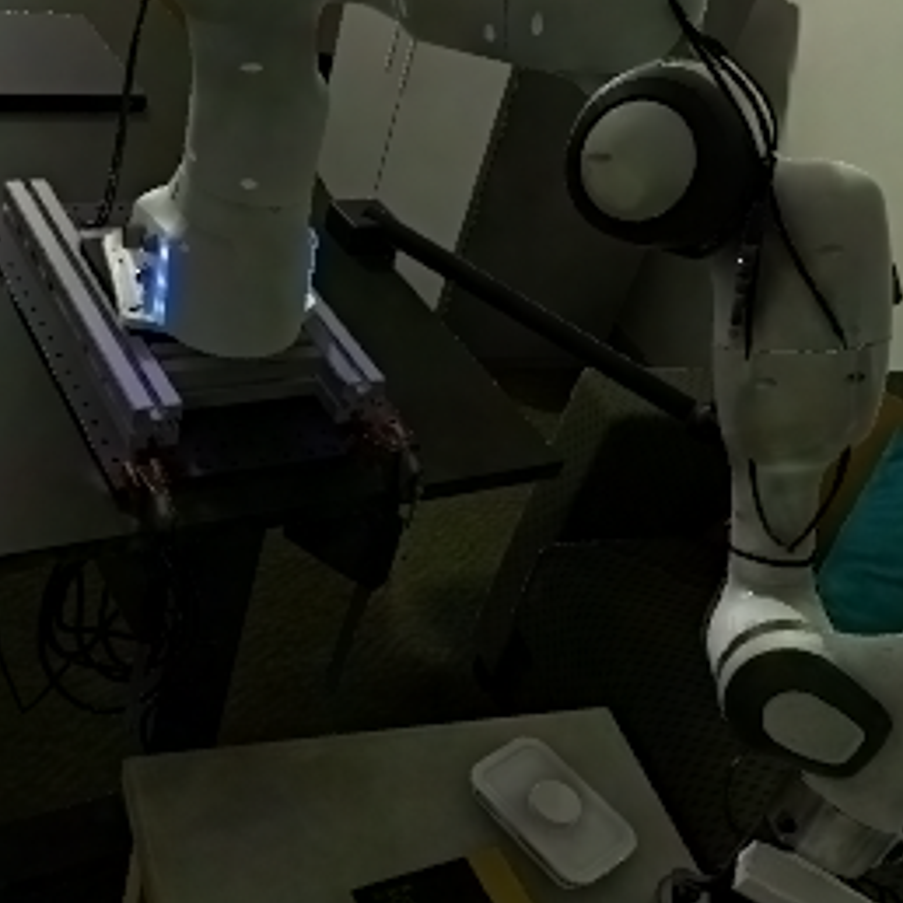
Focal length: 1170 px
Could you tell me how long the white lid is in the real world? 16.0 centimetres
